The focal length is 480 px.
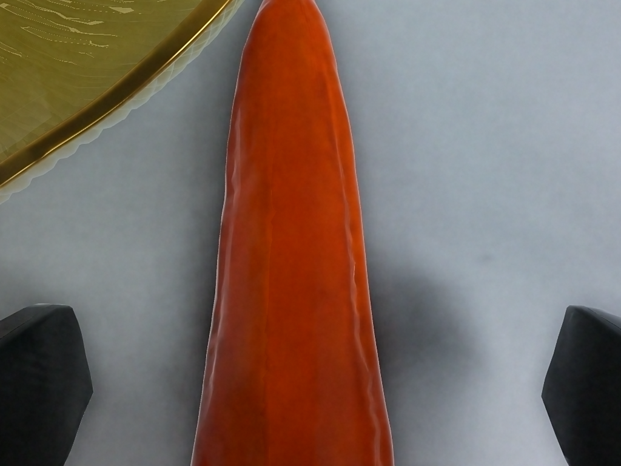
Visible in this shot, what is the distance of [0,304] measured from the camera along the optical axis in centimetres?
10.8

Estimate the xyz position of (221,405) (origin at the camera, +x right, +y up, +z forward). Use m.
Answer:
(-0.015, -0.029, 0.082)

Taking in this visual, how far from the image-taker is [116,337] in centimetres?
10.7

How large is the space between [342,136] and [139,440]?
0.08 metres

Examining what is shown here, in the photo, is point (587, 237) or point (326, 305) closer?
point (326, 305)

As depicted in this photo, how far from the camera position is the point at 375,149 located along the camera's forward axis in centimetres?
11.5

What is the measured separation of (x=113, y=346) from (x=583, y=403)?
0.09 metres

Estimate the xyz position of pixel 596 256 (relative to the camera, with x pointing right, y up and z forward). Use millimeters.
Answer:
(65, -5, 110)

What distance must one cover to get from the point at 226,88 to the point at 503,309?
0.08 metres

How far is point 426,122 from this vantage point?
0.382 feet

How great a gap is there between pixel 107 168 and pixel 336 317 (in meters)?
0.07

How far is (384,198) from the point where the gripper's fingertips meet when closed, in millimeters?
41

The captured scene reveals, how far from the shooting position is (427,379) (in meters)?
0.10

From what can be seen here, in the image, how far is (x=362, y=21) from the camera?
122mm

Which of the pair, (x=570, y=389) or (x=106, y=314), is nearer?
(x=570, y=389)

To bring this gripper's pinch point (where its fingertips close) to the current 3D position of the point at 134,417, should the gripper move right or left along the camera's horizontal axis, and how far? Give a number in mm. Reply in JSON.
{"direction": "left", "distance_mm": 39}

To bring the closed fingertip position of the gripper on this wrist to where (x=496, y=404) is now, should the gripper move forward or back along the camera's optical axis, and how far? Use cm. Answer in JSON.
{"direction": "forward", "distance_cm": 1.8}

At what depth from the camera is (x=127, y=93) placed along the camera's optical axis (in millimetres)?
74

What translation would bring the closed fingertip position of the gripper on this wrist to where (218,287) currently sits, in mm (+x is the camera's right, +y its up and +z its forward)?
(-20, 9, 9)

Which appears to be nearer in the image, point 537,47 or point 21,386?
point 21,386

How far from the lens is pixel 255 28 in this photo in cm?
10.1

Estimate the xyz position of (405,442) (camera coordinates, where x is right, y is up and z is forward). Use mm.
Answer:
(20, -44, 102)

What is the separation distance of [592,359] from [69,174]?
0.11 m

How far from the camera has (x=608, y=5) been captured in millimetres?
123

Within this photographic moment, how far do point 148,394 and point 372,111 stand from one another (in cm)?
8.2
